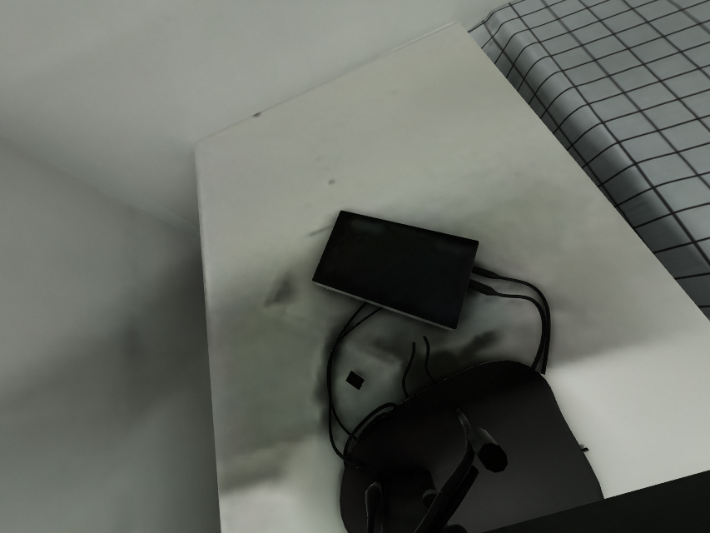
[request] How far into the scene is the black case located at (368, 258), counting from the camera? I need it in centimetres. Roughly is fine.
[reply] 34 centimeters
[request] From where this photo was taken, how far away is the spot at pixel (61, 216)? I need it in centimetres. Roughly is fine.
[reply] 45 centimeters
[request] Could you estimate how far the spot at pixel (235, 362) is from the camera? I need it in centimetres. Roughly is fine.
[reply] 35 centimeters
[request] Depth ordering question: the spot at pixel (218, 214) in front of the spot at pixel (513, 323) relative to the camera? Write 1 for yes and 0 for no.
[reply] 0
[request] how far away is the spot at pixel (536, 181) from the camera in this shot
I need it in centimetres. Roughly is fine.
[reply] 36 centimeters
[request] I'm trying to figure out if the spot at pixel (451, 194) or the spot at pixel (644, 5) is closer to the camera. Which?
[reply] the spot at pixel (451, 194)
